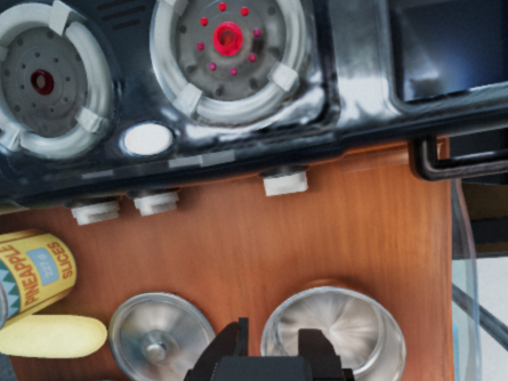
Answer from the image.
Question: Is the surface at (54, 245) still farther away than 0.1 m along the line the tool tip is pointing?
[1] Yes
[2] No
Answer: 2

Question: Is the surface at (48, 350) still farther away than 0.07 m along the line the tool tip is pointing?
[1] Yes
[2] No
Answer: 2

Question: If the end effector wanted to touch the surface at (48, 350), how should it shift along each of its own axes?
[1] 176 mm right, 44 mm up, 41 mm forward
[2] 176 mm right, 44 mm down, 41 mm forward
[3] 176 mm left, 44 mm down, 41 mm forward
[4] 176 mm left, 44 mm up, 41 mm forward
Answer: 3

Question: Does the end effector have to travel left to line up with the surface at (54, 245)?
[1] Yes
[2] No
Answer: 1

